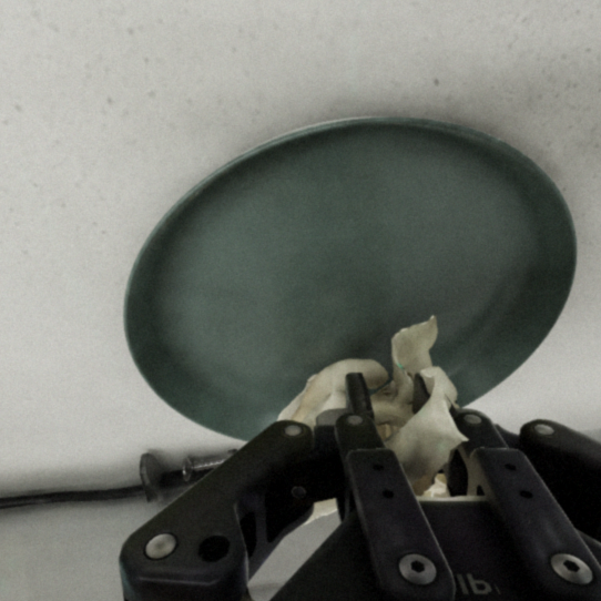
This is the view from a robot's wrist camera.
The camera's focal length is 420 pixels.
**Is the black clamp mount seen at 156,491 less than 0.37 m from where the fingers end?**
yes

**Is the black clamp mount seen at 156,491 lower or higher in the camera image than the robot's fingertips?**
lower

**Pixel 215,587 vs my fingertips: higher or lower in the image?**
lower

